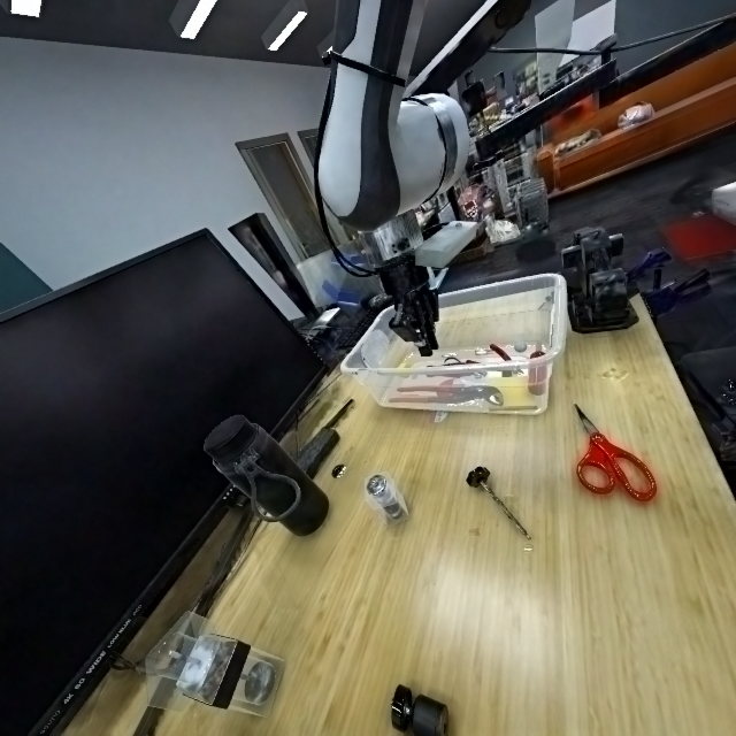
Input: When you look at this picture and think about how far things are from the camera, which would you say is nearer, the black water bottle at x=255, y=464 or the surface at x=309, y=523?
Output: The black water bottle at x=255, y=464.
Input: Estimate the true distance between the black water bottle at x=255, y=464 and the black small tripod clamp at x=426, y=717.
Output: 11.7 inches.
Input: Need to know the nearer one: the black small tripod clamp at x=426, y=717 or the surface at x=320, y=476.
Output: The black small tripod clamp at x=426, y=717.
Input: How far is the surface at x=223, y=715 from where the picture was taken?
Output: 13.1 inches.
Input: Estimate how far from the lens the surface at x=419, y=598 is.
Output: 13.4 inches.
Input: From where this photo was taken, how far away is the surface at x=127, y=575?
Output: 16.1 inches.
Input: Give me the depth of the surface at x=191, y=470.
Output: 19.4 inches.
